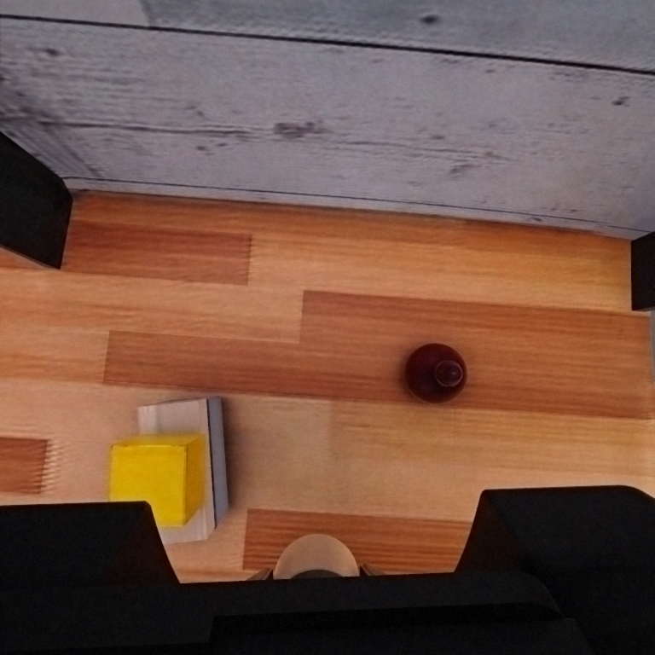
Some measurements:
Estimate the sideways and vertical offset of the yellow block at (160, 478) from the gripper's line of sight.
left: 5.6 centimetres and up: 2.3 centimetres
How far is the blue block at (218, 488) from the end of the gripper fingers?
8.0 centimetres
What left/right and up/down correction puts the dark red wooden bulb at (446, 373) dead ahead of the jaws?
right: 6.2 centimetres and up: 4.2 centimetres
What's the approach distance from the fingertips to the dark red wooden bulb at (446, 373)?
6.8 centimetres
